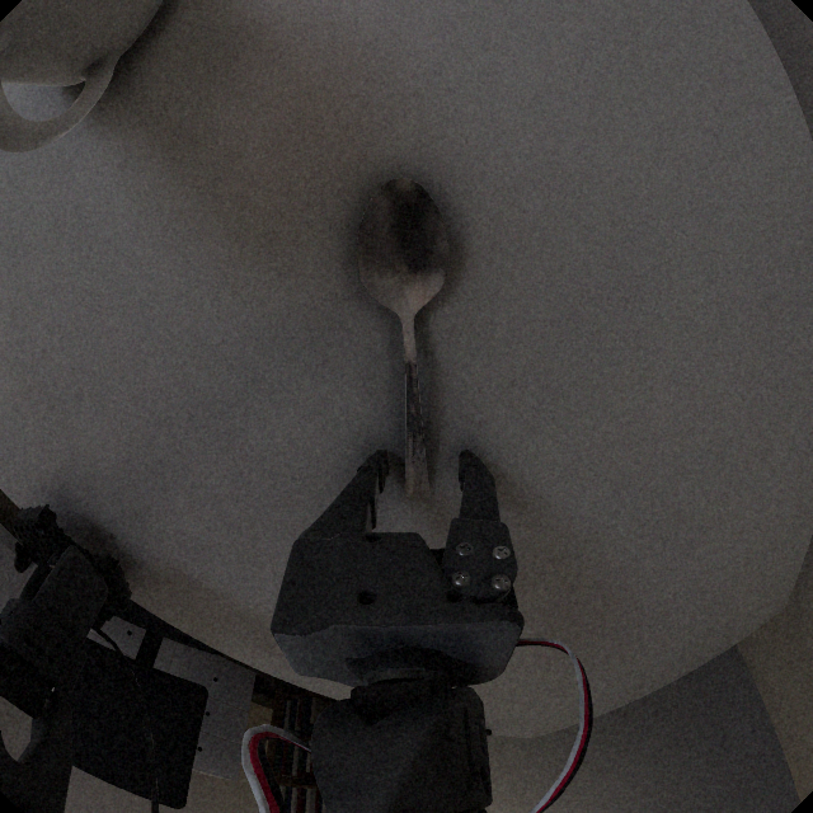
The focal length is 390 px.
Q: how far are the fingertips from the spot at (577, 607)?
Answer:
about 21.3 centimetres
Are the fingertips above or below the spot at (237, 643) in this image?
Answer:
above
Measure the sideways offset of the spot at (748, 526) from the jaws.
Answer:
29.9 centimetres to the right
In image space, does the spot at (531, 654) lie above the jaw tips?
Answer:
no
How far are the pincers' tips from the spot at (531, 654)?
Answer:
about 27.9 centimetres
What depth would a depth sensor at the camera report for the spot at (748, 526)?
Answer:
about 23.5 centimetres
